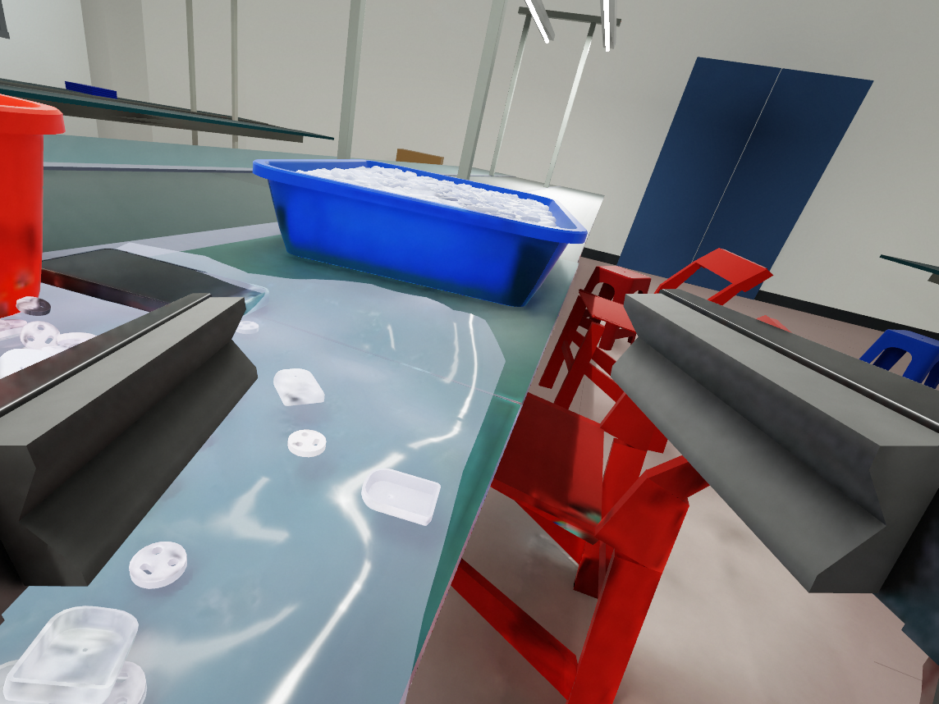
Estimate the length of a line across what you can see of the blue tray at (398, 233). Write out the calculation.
Actual size ≈ 32.2 cm
Edge pixels: (271, 194), (558, 258)
Apparent size = sqrt((558 - 271)^2 + (258 - 194)^2) = 294 px
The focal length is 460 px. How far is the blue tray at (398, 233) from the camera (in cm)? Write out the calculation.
Depth = focal length * actual size / apparent size = 460 * 32.2 / 294 = 50.4 cm
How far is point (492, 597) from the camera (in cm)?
85.1
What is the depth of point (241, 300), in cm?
9.9
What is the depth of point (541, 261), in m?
0.491
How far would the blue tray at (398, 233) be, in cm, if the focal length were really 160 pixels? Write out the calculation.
Depth = focal length * actual size / apparent size = 160 * 32.2 / 294 = 17.5 cm
